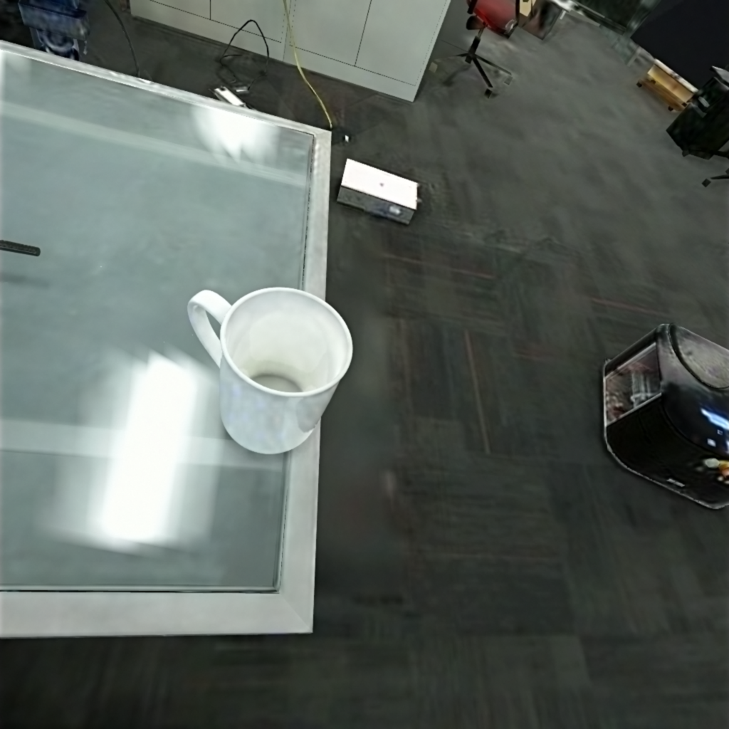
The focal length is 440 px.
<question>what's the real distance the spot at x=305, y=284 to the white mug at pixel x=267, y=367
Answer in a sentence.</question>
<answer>They're about 5.4 in apart.</answer>
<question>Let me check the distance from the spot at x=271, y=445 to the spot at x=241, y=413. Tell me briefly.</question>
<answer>Just about 1.8 in.</answer>
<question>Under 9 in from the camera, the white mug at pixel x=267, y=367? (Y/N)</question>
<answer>N.</answer>
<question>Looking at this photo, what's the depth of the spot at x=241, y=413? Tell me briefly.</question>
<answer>Depth: 12.3 in.</answer>
